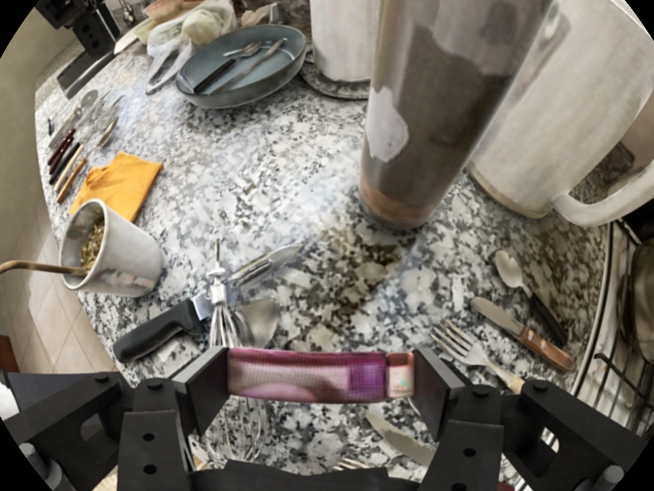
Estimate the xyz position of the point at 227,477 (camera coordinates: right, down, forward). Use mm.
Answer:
(-18, 42, 31)

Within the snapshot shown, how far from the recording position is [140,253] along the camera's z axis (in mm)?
189

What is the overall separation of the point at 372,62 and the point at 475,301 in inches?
11.50

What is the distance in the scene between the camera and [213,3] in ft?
1.11

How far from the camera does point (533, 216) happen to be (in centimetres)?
21.8

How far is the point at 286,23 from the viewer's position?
36.6cm

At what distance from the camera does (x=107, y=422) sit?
44 millimetres

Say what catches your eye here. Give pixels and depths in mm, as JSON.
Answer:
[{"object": "thermos", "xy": [423, 74], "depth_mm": 84}, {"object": "cream handled fork", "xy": [477, 351], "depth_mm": 184}, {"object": "small wooden handled knife", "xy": [513, 325], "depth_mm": 188}, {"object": "black handled knife", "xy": [158, 331], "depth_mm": 185}, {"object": "purple lighter", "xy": [347, 372], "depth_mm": 93}, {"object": "white plastic bag", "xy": [211, 17], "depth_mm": 317}]

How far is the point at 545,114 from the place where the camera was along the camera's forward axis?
0.412ft

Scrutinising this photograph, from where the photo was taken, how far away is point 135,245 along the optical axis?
183 millimetres

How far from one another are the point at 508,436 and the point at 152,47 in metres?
0.69

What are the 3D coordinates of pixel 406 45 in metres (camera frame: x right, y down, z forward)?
(0.031, -0.079, 0.078)

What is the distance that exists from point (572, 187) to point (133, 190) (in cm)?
47.5

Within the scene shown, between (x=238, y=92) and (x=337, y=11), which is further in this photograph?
(x=238, y=92)

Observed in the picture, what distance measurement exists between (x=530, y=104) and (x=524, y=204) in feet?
0.36

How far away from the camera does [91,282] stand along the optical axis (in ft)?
0.46

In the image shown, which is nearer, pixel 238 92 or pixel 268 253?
pixel 268 253

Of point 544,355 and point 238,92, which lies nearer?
point 544,355
